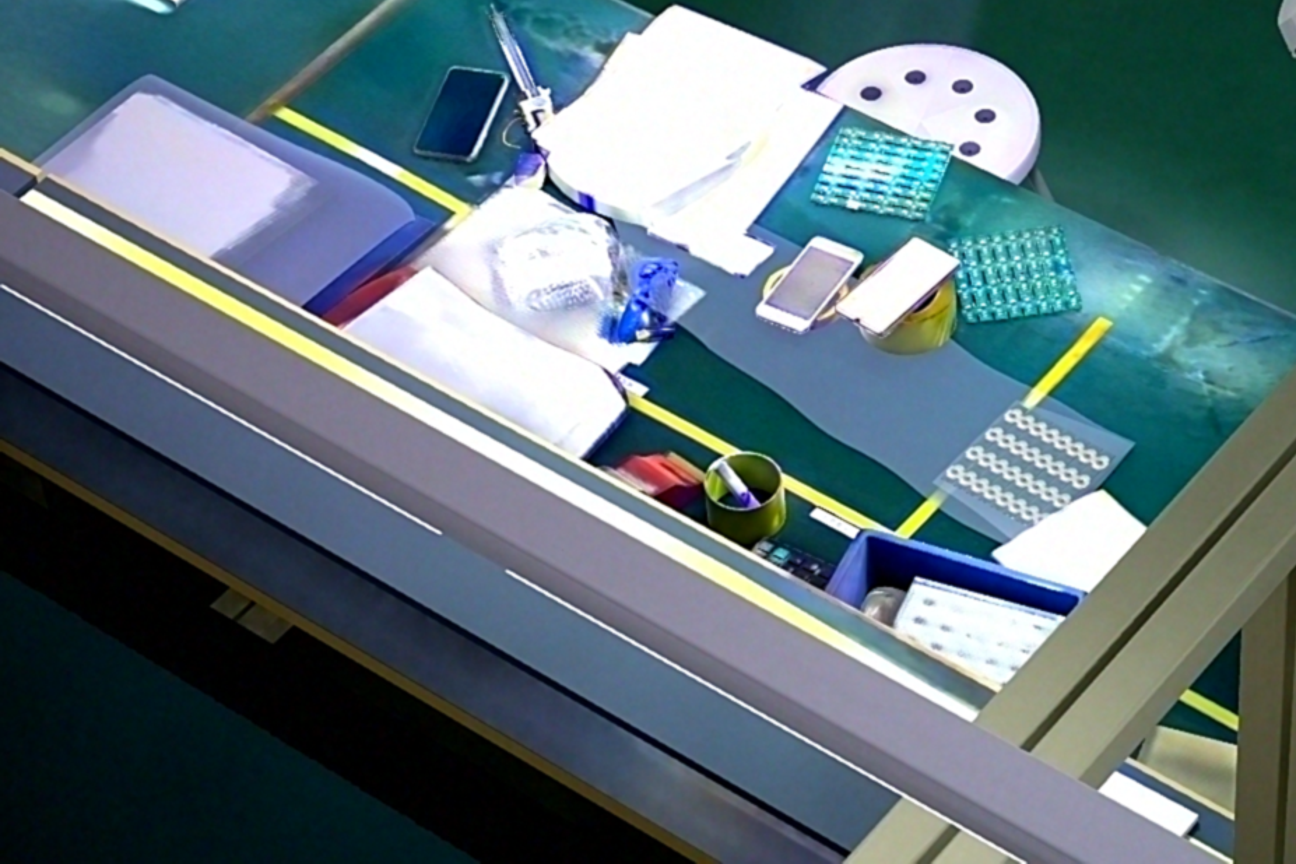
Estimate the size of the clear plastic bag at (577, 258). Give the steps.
True span ≈ 12.4 cm
Endpoints: (513, 271), (619, 250)
Apparent span = √((619 - 513)² + (271 - 250)²) = 108 px
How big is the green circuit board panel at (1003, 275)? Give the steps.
True span ≈ 13.1 cm
Endpoints: (956, 282), (1070, 266)
Apparent span = √((1070 - 956)² + (282 - 266)²) = 115 px
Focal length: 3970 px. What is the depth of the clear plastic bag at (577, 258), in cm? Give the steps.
Distance = focal length × true span / apparent span = 3970 × 12.4 / 108 = 455.8 cm
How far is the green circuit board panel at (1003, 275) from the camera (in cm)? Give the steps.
Distance = focal length × true span / apparent span = 3970 × 13.1 / 115 = 452.2 cm
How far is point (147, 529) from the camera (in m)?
4.324
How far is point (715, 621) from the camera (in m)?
2.492
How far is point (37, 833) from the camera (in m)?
4.032
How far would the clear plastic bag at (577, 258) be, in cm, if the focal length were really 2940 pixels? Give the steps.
Distance = focal length × true span / apparent span = 2940 × 12.4 / 108 = 337.6 cm
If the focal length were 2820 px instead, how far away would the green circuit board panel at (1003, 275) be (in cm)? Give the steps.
Distance = focal length × true span / apparent span = 2820 × 13.1 / 115 = 321.2 cm
